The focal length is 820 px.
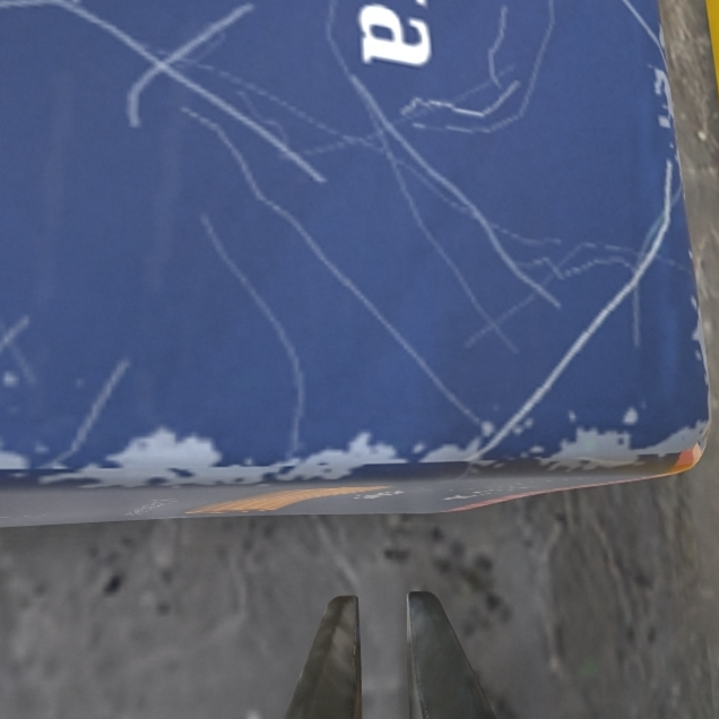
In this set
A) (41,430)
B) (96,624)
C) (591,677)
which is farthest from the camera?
(591,677)

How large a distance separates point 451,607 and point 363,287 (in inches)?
3.46

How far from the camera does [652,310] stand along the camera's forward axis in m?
0.080

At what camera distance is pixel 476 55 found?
0.080 metres

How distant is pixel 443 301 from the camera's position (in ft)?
0.235

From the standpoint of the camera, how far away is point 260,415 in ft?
0.208

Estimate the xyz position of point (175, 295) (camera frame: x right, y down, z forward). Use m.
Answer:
(-0.014, -0.005, 0.064)

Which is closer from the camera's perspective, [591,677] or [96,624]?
[96,624]

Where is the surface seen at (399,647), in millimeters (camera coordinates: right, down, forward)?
(7, 47, 137)

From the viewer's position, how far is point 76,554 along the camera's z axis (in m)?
0.125

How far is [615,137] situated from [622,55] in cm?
1.1

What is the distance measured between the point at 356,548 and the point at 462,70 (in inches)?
3.35

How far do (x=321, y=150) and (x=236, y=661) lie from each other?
0.287 feet

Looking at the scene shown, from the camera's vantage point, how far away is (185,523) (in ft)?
0.430

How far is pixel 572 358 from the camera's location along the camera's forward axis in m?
0.075

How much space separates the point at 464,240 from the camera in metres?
0.074

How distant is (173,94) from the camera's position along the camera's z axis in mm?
68

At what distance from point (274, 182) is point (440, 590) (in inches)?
3.66

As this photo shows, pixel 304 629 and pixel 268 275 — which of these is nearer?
pixel 268 275

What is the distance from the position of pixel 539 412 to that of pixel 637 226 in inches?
0.95

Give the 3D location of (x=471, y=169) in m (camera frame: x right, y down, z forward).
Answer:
(0.011, -0.018, 0.076)

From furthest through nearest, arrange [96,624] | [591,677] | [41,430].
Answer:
[591,677], [96,624], [41,430]

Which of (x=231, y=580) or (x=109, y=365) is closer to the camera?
(x=109, y=365)
